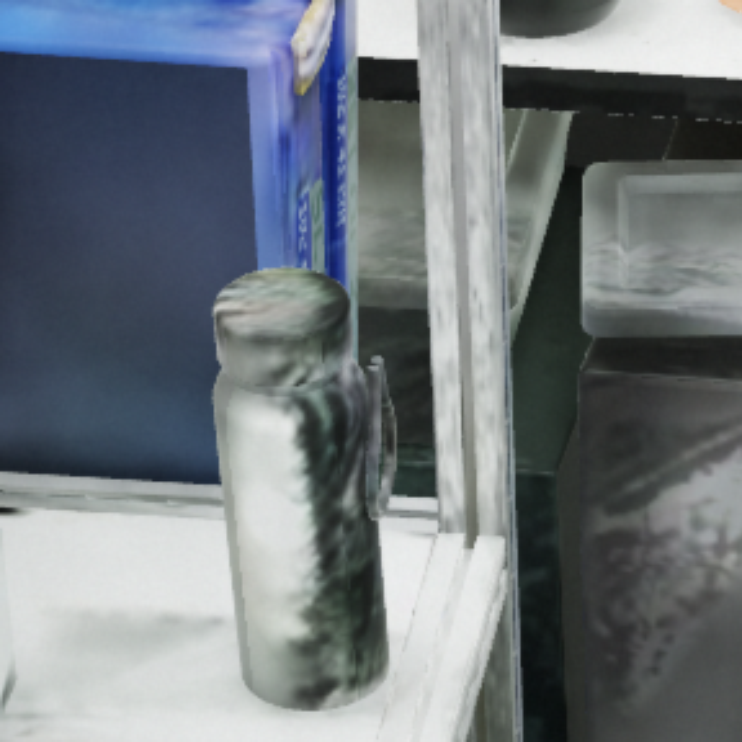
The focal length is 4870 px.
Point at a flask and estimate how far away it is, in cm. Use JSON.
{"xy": [318, 480], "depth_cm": 250.1}
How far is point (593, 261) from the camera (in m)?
3.123
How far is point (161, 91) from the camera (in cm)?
262.6
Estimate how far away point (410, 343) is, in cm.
310.3
